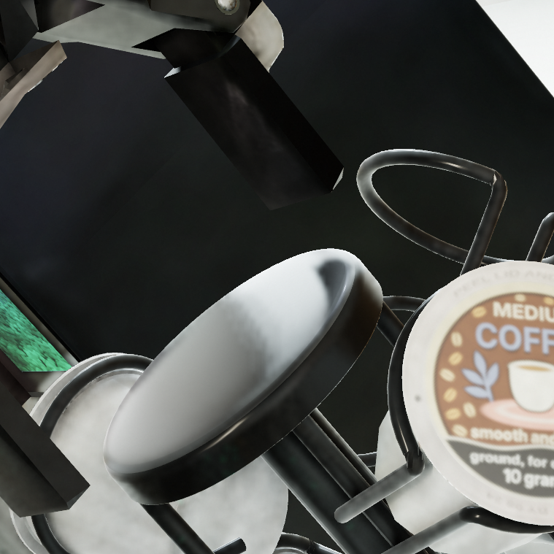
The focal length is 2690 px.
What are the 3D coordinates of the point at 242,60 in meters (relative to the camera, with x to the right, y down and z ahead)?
(-0.007, -0.043, 0.541)

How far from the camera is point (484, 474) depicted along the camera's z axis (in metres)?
0.474

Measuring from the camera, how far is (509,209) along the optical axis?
3.538 feet

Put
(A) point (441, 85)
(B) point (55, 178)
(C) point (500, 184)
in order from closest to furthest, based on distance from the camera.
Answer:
(C) point (500, 184)
(B) point (55, 178)
(A) point (441, 85)

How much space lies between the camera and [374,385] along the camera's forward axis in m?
1.048

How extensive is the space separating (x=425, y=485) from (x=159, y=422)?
0.065 meters

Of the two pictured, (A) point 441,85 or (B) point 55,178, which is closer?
(B) point 55,178

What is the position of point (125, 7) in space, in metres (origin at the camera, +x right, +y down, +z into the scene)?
(-0.029, -0.052, 0.523)

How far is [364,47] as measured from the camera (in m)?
1.050

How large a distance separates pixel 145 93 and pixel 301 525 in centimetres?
17.6

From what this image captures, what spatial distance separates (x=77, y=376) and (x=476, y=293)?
0.132 m

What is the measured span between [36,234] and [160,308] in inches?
2.25

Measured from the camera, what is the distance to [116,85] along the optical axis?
1.002 metres

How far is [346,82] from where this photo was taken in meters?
1.046

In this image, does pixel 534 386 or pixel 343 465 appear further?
pixel 343 465

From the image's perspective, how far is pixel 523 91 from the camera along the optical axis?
108.2 centimetres

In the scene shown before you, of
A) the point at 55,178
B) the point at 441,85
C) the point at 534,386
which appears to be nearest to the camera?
the point at 534,386

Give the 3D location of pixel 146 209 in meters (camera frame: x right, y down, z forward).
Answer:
(-0.049, -0.025, 1.007)

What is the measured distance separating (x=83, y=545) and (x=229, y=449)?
0.089m

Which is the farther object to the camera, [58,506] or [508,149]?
[508,149]

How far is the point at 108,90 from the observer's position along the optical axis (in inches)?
39.39

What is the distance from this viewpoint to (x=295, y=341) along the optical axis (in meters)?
0.518

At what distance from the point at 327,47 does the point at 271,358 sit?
1.755 feet
